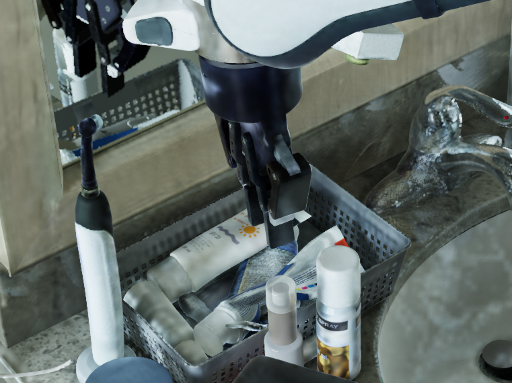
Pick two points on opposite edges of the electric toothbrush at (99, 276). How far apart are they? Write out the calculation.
Actual size: about 2.8 cm
Opposite edges: (83, 279), (119, 274)
Apparent size = sqrt((119 - 83)^2 + (279 - 274)^2) = 36 px
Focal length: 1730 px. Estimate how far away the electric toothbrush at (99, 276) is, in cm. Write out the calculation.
Depth = focal length * actual size / apparent size = 1730 * 2.8 / 36 = 134.6 cm
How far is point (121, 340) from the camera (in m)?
1.40
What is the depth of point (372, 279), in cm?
143.2
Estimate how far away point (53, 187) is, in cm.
137.7
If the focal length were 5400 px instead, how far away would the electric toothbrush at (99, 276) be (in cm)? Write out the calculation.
Depth = focal length * actual size / apparent size = 5400 * 2.8 / 36 = 420.0 cm
